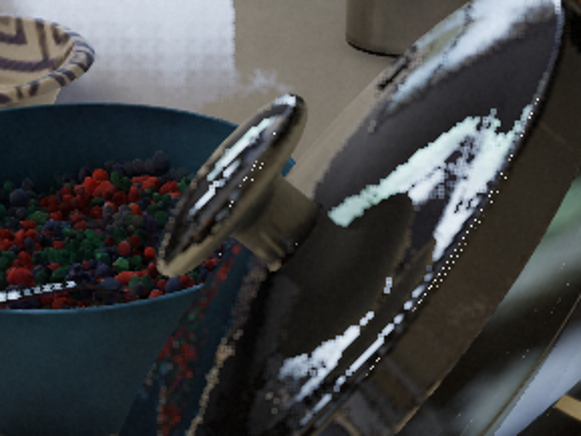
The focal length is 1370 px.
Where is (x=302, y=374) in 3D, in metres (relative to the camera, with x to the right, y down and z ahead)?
(0.002, 0.023, 0.207)

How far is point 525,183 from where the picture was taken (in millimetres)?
196

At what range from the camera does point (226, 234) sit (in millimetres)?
231

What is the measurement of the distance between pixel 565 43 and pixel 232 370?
0.077 meters

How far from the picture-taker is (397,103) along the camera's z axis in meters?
0.259

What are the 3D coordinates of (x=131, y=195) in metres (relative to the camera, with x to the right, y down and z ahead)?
(-0.063, -0.009, 0.546)

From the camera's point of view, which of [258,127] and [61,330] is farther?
[61,330]

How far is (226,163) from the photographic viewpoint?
0.238 m

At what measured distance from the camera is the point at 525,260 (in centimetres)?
19.4

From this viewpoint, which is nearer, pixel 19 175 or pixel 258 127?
pixel 258 127

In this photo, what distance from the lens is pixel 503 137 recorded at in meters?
0.204

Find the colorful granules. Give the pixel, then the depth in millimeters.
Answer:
(129, 187), 553 millimeters

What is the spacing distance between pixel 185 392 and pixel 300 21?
655 millimetres

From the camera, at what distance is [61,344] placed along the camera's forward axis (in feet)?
1.370

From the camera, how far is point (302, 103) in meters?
0.242

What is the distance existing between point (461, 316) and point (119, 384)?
0.869 feet

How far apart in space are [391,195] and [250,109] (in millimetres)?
523

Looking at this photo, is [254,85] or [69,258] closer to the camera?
[69,258]
